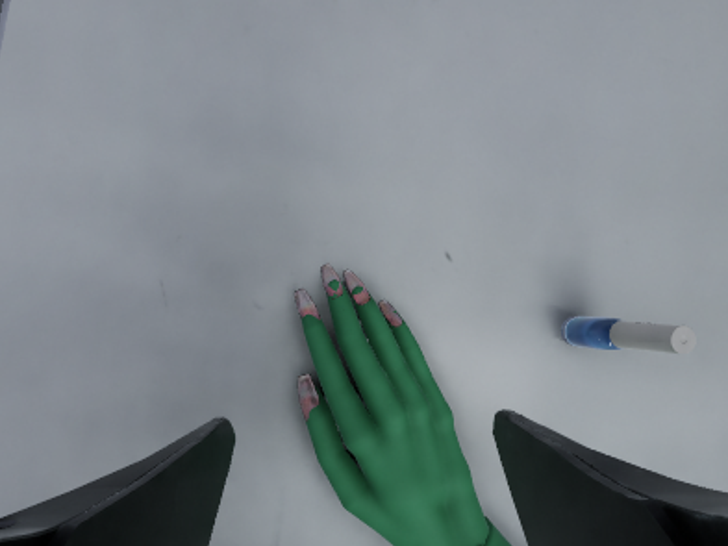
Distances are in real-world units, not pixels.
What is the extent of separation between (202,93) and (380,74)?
11.8cm

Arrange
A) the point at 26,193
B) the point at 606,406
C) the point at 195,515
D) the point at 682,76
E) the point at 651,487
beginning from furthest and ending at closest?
the point at 682,76, the point at 606,406, the point at 26,193, the point at 195,515, the point at 651,487

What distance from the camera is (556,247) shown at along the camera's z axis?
1.016 feet

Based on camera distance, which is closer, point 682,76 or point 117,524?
point 117,524

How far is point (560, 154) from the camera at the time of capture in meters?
0.316

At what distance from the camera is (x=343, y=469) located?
0.256 m

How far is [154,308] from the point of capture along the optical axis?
26.8 cm

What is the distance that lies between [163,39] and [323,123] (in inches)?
4.42

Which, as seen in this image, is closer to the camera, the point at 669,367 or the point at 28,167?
the point at 28,167

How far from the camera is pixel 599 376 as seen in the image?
1.004ft

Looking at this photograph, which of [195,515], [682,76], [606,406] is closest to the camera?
[195,515]

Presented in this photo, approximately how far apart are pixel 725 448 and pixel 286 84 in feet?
1.348

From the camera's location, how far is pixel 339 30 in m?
0.300

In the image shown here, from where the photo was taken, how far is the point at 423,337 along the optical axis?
0.953ft

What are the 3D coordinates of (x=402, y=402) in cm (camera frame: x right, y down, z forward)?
(2.4, 8.0, 26.1)

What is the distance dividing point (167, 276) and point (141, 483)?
20.7 centimetres

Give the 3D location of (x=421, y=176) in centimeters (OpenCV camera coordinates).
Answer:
(3.9, -6.5, 30.0)

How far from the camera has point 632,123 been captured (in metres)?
0.326

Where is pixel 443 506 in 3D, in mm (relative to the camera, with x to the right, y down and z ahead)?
(48, 142, 255)

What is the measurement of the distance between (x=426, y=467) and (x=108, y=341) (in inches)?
8.20

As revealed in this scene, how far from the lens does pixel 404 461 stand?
24.9 cm

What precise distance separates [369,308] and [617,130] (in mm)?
229

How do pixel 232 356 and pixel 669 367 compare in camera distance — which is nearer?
pixel 232 356
